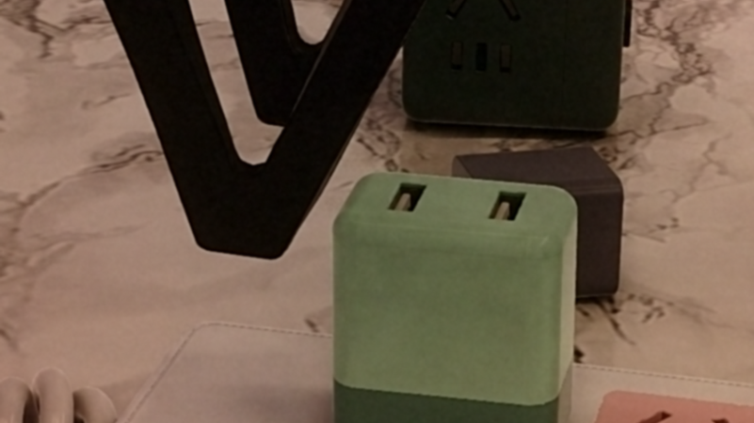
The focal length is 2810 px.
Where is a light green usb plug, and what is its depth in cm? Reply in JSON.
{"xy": [431, 257], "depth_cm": 48.6}
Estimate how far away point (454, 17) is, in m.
0.732
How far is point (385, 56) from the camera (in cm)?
43.1
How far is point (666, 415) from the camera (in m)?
0.524
